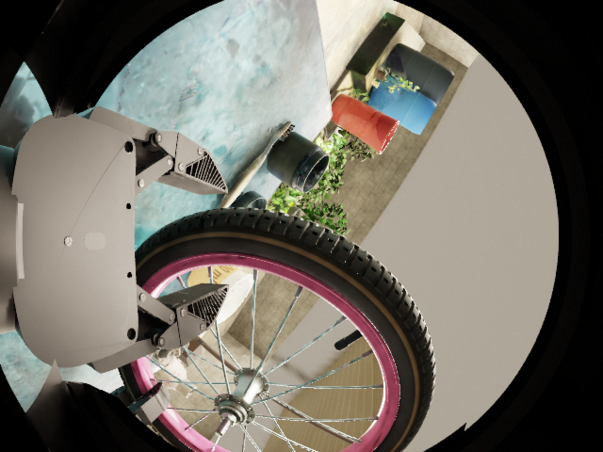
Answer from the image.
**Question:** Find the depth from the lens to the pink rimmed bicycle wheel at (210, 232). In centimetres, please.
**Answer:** 19.3 cm.

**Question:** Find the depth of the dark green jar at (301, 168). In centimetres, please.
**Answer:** 36.8 cm.

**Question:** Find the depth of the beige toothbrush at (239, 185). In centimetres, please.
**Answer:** 34.2 cm.

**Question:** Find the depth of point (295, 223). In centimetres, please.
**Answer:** 18.9 cm.

